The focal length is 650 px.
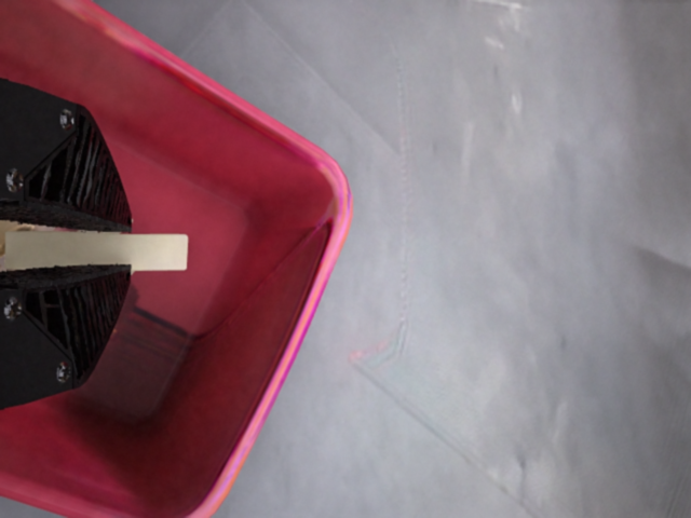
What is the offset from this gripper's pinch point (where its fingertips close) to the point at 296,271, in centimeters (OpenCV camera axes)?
(5.4, 0.8, 2.4)

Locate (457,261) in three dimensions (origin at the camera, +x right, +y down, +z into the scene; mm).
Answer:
(53, 1, 312)

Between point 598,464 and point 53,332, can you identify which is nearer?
point 53,332

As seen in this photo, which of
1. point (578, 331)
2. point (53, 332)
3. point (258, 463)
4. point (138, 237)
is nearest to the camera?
point (53, 332)

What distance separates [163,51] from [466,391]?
0.21m

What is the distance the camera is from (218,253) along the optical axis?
26.4 cm

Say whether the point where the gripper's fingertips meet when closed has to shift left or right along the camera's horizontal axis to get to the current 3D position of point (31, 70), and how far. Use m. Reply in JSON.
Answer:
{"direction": "left", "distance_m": 0.039}

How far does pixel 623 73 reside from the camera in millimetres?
353

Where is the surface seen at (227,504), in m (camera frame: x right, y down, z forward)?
(-0.049, 0.101, 0.269)

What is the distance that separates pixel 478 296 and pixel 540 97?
0.11m

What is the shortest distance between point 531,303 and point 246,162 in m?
0.17

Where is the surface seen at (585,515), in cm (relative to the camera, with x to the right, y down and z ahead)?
(12.7, 13.6, 34.6)

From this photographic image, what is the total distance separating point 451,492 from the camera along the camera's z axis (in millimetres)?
313

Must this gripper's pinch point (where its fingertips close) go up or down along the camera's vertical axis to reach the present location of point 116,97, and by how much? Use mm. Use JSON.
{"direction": "up", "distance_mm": 52}

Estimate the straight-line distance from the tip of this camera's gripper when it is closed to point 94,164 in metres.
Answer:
0.04

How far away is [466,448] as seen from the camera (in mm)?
316

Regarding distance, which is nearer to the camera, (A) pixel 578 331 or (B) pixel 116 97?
(B) pixel 116 97

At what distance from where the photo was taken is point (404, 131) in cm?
30.0

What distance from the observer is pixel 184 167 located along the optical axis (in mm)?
255

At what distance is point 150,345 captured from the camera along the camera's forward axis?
0.832 feet

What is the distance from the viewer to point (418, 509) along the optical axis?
30.6 centimetres

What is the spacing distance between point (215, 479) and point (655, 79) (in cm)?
31.5

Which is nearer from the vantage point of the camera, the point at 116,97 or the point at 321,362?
the point at 116,97

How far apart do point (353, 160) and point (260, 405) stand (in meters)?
0.13

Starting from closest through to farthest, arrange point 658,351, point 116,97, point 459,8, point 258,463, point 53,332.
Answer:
point 53,332
point 116,97
point 258,463
point 459,8
point 658,351

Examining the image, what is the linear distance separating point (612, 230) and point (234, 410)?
23.5cm

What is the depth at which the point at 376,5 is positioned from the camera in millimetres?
294
